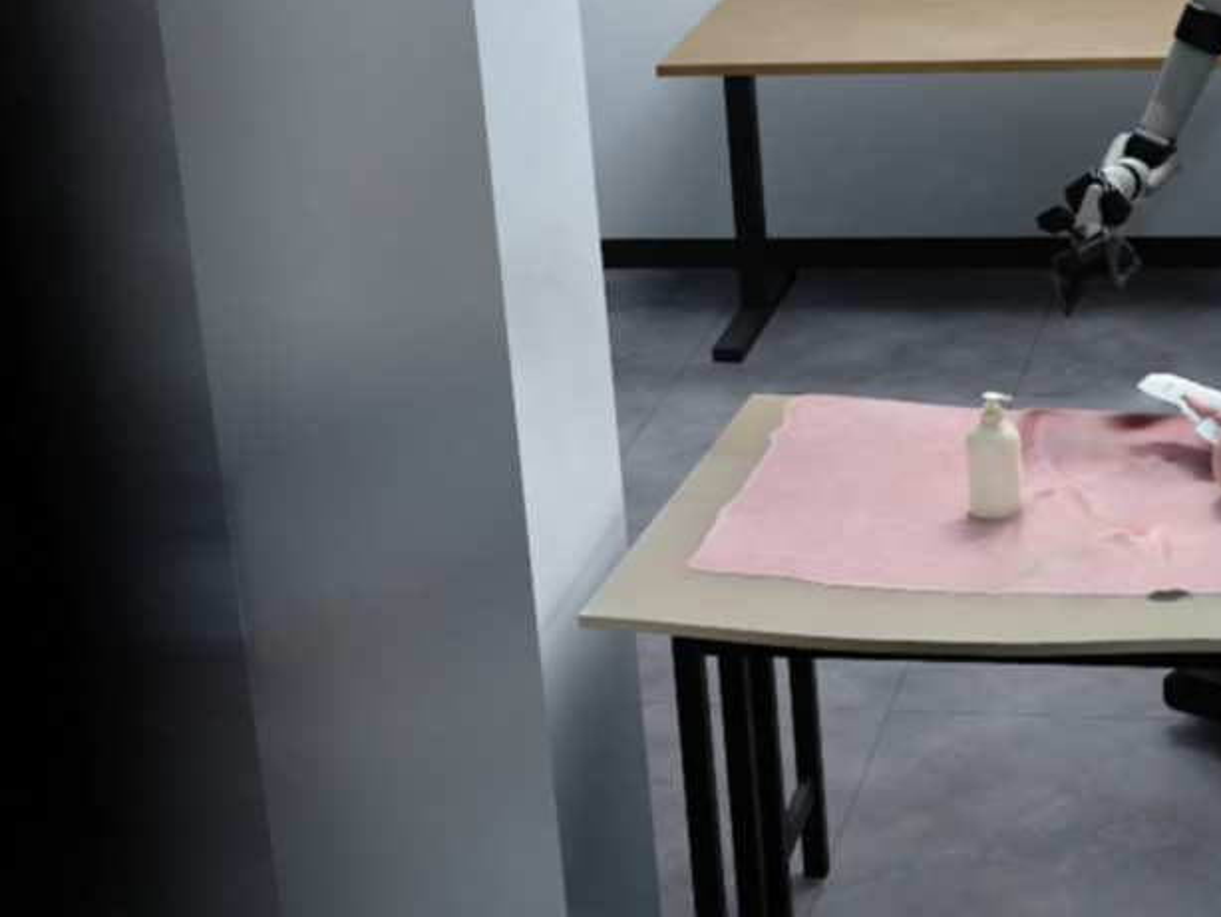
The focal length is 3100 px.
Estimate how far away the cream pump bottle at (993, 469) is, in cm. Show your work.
Real span ≈ 13.2 cm
Edges: (990, 426), (997, 518)
Span in the image = sqrt((997 - 990)^2 + (518 - 426)^2) = 92 px
Distance = focal length * real span / span in the image = 3100 * 13.2 / 92 = 444.8 cm
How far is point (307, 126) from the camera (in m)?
4.373
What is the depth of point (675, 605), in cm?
407.0
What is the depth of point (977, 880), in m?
4.849
